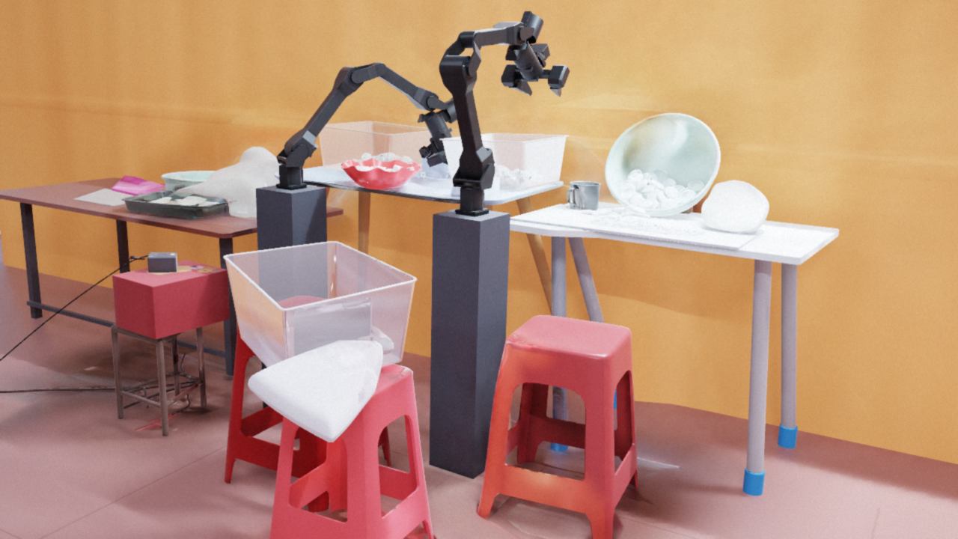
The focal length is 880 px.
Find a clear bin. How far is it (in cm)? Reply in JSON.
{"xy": [293, 312], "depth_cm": 165.7}
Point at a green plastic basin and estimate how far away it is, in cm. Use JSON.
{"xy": [661, 146], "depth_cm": 260.3}
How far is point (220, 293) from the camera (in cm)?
253.7
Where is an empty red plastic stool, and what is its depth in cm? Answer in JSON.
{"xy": [546, 355], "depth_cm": 196.7}
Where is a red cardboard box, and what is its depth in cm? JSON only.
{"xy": [143, 302], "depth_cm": 238.5}
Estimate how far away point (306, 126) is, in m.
2.51
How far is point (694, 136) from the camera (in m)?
2.55
